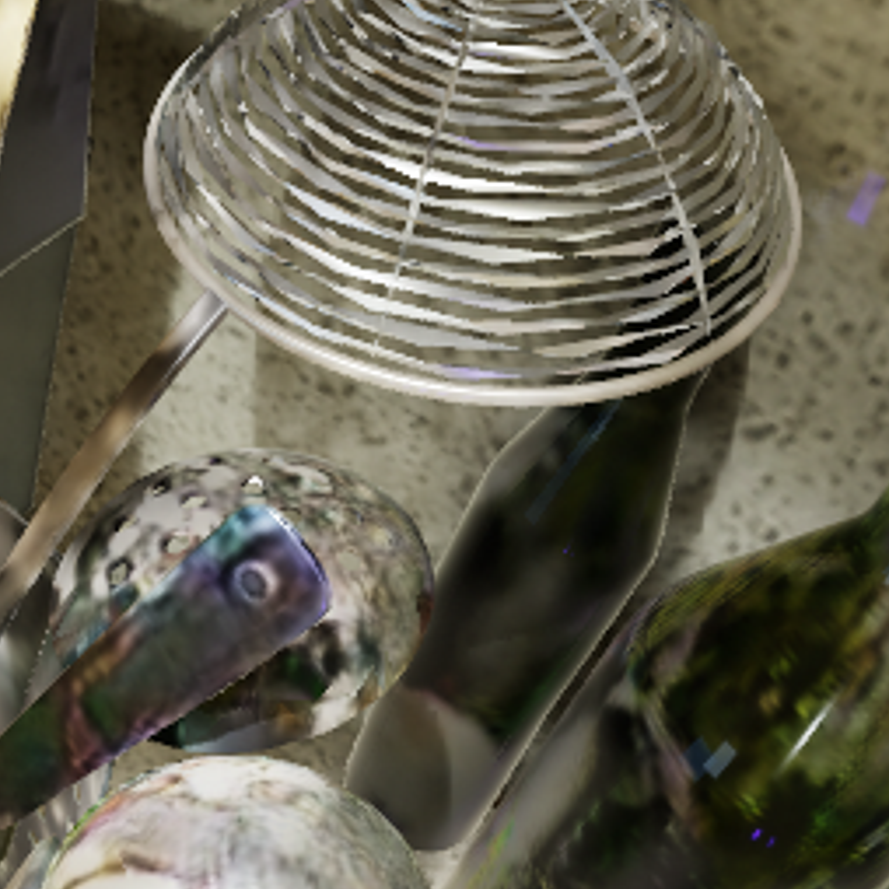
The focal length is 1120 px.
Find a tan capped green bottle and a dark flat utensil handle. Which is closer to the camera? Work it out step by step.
Tan capped green bottle: pixel (701, 869), depth ~ 22.0 cm
Dark flat utensil handle: pixel (96, 712), depth ~ 16.0 cm
Comparison: 16.0 < 22.0
Closer: dark flat utensil handle
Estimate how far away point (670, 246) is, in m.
0.246
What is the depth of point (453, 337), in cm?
18.3
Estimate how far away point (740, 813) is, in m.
0.212
